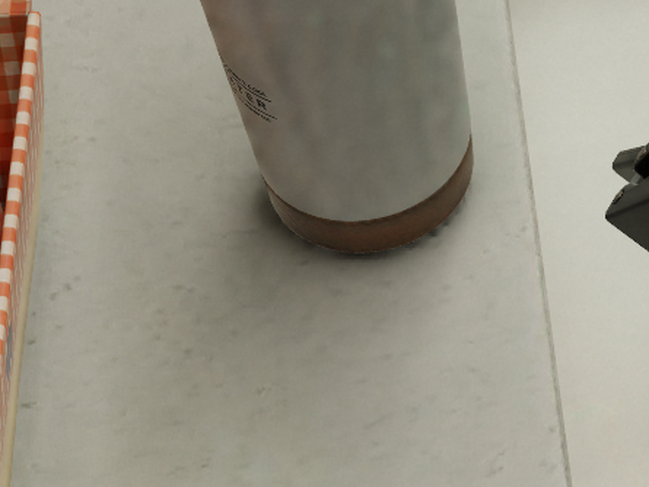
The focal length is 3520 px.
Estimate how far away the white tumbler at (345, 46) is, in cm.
117.3
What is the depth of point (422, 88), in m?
1.17
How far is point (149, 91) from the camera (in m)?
1.29
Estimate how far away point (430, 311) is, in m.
1.21
